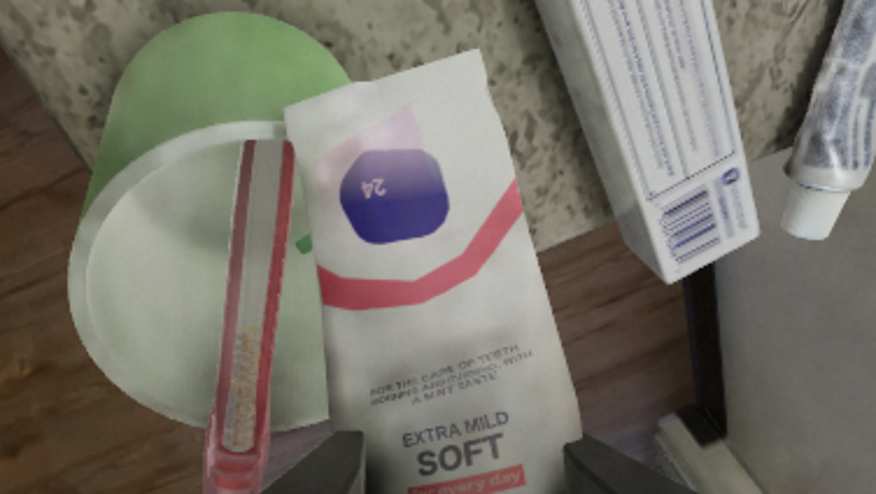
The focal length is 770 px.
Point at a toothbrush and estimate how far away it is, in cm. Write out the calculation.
Position in the image: (238, 464)
Edges: (221, 334), (274, 339)
Size in pixels = √((274 - 221)² + (339 - 334)²) = 53 px
Real size ≈ 1.2 cm
Distance = focal length × real size / size in pixels = 770 × 1.2 / 53 = 17.4 cm
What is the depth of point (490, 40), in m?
0.224
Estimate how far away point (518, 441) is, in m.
0.099
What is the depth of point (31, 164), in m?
1.066
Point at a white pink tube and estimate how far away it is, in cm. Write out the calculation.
Position in the image: (413, 168)
Edges: (326, 367), (549, 307)
Size in pixels = √((549 - 326)² + (367 - 307)²) = 231 px
Real size ≈ 3.4 cm
Distance = focal length × real size / size in pixels = 770 × 3.4 / 231 = 11.3 cm
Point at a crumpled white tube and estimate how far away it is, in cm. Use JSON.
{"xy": [851, 78], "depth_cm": 24.5}
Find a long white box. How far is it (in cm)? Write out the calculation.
Position in the image: (634, 68)
Edges: (582, 130), (729, 75)
Size in pixels = √((729 - 582)² + (130 - 75)²) = 157 px
Real size ≈ 4.4 cm
Distance = focal length × real size / size in pixels = 770 × 4.4 / 157 = 21.6 cm
